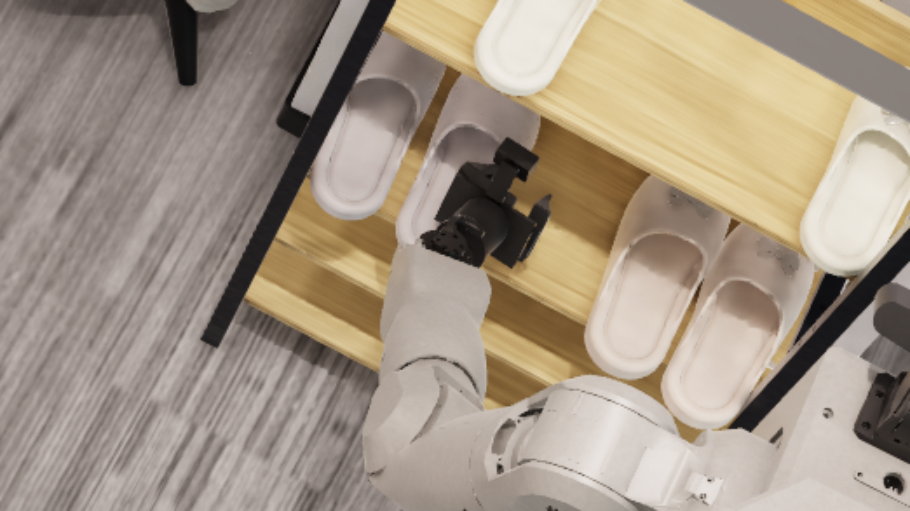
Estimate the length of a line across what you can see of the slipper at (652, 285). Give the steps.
Physical size ≈ 9.9 cm
Opposite edges: (608, 263), (688, 304)
Size in the image = √((688 − 608)² + (304 − 263)²) = 90 px
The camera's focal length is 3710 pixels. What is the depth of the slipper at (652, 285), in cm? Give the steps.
Depth = focal length × physical size ÷ size in the image = 3710 × 9.9 ÷ 90 = 408.1 cm
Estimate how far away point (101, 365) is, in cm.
444.4
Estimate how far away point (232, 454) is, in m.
4.446
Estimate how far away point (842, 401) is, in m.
3.053
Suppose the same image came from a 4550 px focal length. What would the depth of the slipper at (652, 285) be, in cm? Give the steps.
Depth = focal length × physical size ÷ size in the image = 4550 × 9.9 ÷ 90 = 500.5 cm
